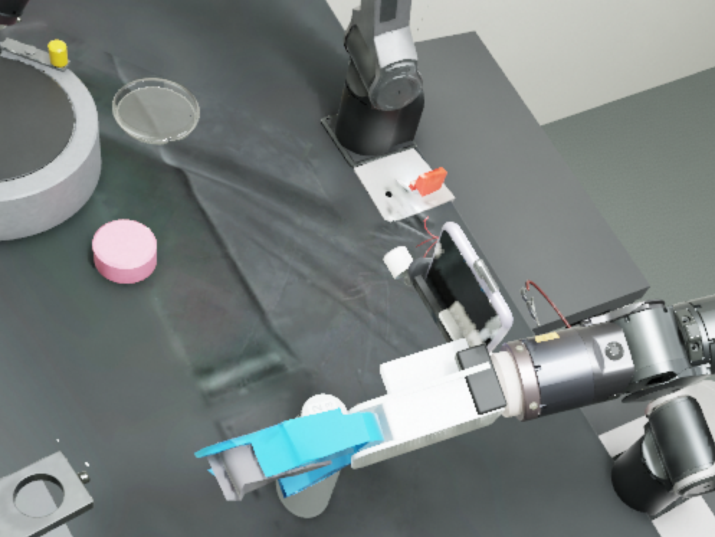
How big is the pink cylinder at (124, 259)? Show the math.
Physical span ≈ 6.6 cm
Endpoints: (124, 220), (124, 283)
Apparent span = 283 - 220 = 63 px
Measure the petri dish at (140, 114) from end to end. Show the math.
Physical span ≈ 9.7 cm
Endpoints: (112, 110), (199, 110)
Apparent span = 199 - 112 = 87 px
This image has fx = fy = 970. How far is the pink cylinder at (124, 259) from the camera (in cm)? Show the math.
Distance = focal length × physical span / apparent span = 970 × 6.6 / 63 = 101.6 cm
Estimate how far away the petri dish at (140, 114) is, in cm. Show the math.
Distance = focal length × physical span / apparent span = 970 × 9.7 / 87 = 108.1 cm
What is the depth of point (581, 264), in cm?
118.6
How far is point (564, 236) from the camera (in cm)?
120.1
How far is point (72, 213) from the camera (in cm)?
102.4
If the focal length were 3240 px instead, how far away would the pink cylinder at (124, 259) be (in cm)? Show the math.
Distance = focal length × physical span / apparent span = 3240 × 6.6 / 63 = 339.4 cm
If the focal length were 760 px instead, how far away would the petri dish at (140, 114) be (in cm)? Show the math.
Distance = focal length × physical span / apparent span = 760 × 9.7 / 87 = 84.7 cm
